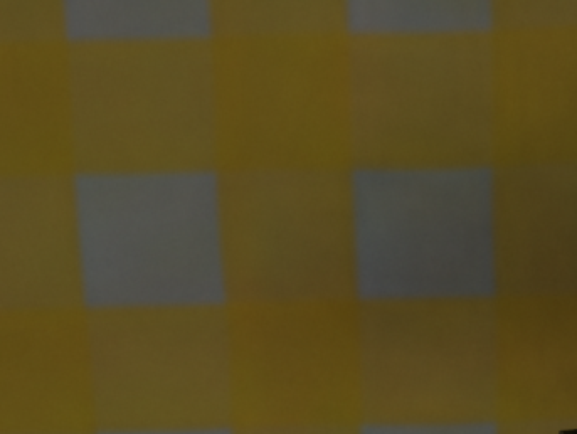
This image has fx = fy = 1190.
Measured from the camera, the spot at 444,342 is 24.5 cm away.
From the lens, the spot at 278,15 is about 23.6 cm away.
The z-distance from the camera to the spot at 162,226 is 24.5 cm.
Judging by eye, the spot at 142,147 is 24.2 cm from the camera.
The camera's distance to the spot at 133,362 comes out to 25.0 cm.
